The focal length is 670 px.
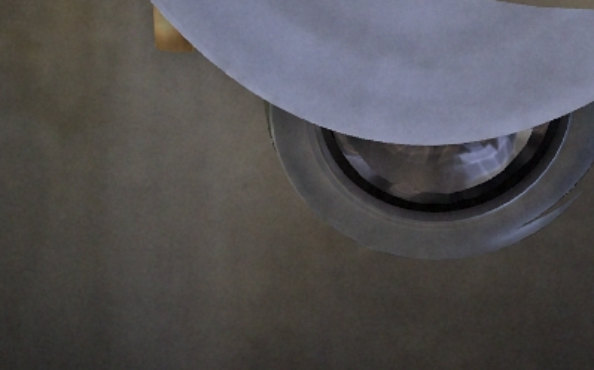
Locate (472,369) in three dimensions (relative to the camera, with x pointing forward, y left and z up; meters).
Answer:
(0.261, -0.068, -0.072)

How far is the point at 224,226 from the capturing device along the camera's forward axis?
0.237 m

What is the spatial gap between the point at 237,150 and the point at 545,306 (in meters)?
0.126

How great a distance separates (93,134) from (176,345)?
91 millimetres

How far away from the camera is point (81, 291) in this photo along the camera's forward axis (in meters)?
0.253

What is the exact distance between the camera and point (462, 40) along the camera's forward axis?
18.1 centimetres

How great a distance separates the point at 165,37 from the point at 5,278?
4.71 inches

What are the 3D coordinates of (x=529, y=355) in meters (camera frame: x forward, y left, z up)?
(0.257, -0.089, -0.065)

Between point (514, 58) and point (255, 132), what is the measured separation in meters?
0.084

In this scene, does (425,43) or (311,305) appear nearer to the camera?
(425,43)

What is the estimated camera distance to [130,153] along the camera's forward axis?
22.6 centimetres

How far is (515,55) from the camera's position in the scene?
179 millimetres

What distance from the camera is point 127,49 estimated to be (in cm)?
21.0

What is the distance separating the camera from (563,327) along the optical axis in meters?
0.250

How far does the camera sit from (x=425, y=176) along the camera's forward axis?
23.6 cm

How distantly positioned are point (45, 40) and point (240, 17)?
0.072 meters

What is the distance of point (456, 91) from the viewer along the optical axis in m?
0.183

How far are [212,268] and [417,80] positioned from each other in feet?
0.351

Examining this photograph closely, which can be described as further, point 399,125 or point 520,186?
point 520,186

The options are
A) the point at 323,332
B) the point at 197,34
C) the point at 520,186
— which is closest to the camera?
the point at 197,34

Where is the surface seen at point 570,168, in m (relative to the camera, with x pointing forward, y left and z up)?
(0.225, -0.091, 0.005)

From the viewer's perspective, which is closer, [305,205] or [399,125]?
[399,125]

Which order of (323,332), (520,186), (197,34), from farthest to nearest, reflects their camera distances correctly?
(323,332)
(520,186)
(197,34)
